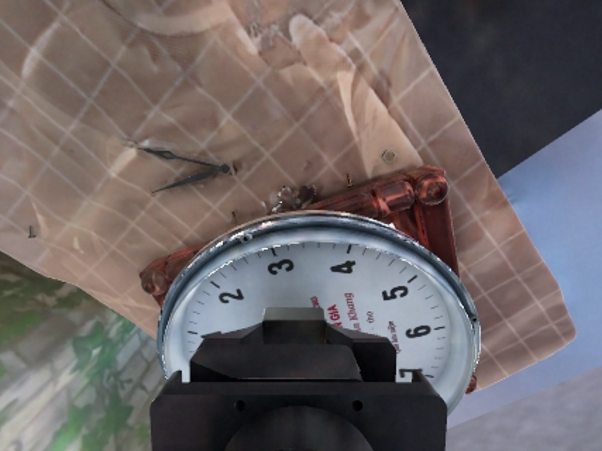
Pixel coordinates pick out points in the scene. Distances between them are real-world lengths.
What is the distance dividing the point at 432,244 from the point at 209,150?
0.214 meters

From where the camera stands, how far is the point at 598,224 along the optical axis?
775 mm

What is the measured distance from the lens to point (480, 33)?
389 mm

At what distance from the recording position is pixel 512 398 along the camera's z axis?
104.3 centimetres

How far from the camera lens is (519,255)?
26.1cm

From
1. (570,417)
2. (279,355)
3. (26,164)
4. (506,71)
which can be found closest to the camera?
(279,355)

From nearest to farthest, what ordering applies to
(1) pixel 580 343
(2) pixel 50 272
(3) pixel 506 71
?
(2) pixel 50 272 → (3) pixel 506 71 → (1) pixel 580 343

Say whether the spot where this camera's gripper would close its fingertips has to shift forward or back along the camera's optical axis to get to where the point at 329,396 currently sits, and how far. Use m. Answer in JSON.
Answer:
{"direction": "back", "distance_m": 0.103}

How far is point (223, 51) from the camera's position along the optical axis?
18.8cm

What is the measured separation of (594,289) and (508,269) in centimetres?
97.4

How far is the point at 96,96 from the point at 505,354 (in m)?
0.509

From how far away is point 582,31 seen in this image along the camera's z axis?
0.394 metres

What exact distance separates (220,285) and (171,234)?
8.4 cm

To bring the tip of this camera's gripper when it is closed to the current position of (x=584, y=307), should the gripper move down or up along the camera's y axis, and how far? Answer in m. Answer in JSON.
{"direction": "down", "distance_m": 0.203}

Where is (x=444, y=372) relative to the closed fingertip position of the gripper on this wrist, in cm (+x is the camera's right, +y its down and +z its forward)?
(14.5, 6.3, 5.8)

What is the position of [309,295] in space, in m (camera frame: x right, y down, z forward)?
(0.006, 0.061, 0.212)

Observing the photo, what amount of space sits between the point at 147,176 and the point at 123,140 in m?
0.035

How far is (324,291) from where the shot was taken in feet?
0.691

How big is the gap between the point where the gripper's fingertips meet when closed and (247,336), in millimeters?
70

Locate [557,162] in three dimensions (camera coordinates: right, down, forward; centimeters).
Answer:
(70.1, -17.2, 70.5)

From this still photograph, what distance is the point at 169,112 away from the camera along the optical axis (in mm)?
201

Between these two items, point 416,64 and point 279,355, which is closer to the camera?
point 279,355

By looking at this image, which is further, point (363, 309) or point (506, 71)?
point (506, 71)

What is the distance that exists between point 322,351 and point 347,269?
0.103 metres

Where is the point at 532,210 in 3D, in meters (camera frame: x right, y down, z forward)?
(0.678, -0.043, 0.753)

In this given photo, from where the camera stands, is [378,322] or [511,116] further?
[511,116]

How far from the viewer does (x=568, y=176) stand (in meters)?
0.720
